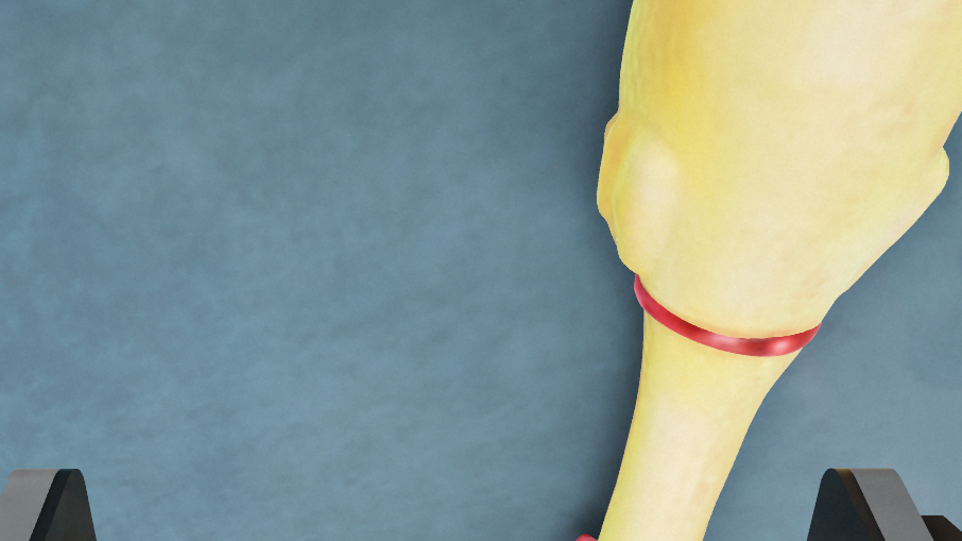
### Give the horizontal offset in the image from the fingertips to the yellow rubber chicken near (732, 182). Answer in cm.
5.8 cm right

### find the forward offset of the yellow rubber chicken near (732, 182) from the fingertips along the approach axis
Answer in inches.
about 3.9 in

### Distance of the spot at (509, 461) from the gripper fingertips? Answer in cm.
about 19.5 cm

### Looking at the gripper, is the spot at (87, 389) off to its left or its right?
left

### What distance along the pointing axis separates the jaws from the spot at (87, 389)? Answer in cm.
about 16.4 cm

